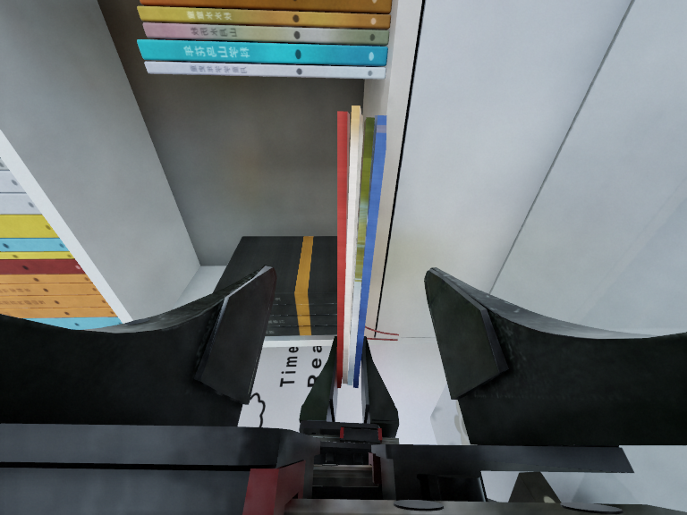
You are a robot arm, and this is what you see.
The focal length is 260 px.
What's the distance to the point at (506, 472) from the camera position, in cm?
36.1
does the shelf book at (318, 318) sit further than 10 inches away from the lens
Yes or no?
yes
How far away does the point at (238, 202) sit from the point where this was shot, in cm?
52.1
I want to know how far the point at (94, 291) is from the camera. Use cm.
37.7
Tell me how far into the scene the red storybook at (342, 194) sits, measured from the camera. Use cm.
15.9
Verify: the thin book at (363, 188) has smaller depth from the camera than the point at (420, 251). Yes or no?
yes
